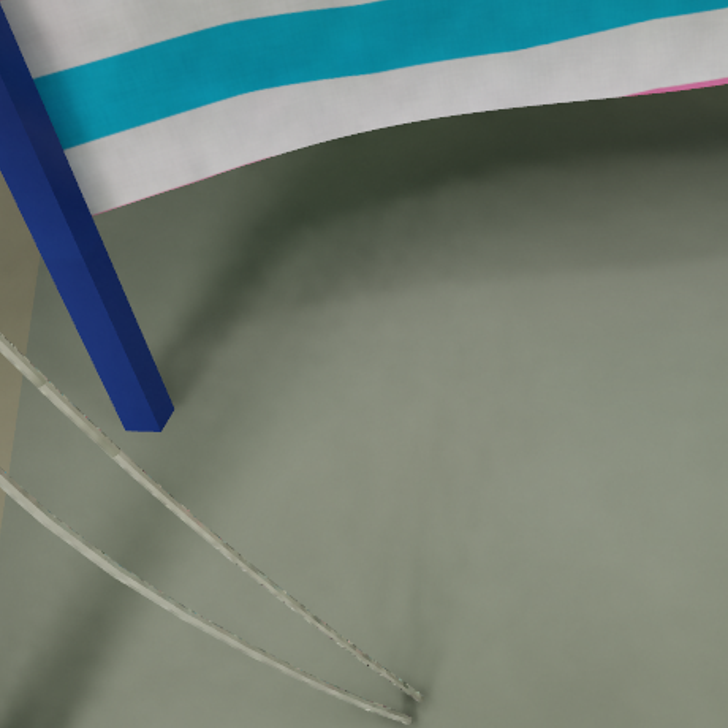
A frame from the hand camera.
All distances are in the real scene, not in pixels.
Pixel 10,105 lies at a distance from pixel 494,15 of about 17.3 inches.
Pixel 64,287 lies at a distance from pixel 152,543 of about 10.0 inches.
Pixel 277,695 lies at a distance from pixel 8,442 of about 18.3 inches.
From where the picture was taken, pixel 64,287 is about 35.4 inches away.
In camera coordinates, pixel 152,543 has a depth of 35.6 inches.
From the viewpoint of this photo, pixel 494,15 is 32.8 inches away.
